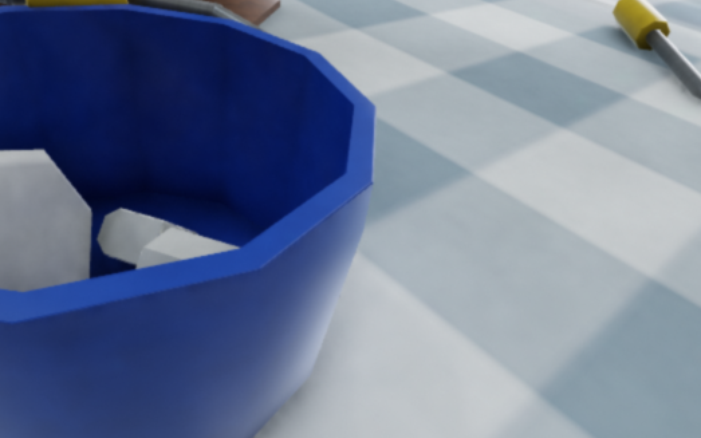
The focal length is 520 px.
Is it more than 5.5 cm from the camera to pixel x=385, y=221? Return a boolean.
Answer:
True
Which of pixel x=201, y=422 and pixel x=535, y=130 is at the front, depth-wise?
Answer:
pixel x=201, y=422
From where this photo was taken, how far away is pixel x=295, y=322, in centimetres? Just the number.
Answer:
6.6
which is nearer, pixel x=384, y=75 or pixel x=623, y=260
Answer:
pixel x=623, y=260
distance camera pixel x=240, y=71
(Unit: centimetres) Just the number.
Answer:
10.4
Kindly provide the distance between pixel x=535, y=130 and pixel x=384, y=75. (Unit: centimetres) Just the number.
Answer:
6.1
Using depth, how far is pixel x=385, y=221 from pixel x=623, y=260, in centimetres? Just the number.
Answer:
6.1
